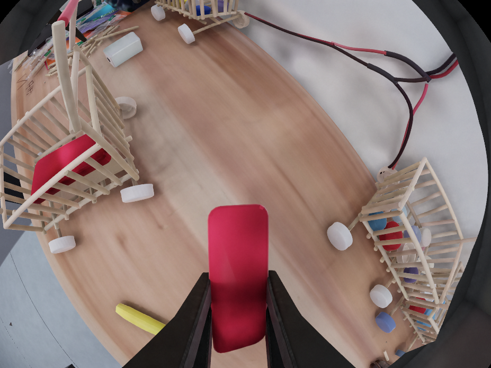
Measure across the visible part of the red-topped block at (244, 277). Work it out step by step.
Actual size ≈ 2.6 cm
Edges: (209, 279), (267, 277)
Size in pixels = sqrt((267 - 209)^2 + (279 - 277)^2) = 58 px
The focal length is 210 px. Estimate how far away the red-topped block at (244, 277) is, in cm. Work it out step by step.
Distance from the camera = focal length * actual size / size in pixels = 210 * 2.6 / 58 = 9.4 cm
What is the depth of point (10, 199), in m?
0.10
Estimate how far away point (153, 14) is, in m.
0.21
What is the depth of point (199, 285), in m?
0.08
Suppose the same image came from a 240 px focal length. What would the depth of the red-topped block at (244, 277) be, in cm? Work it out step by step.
Distance from the camera = focal length * actual size / size in pixels = 240 * 2.6 / 58 = 10.8 cm
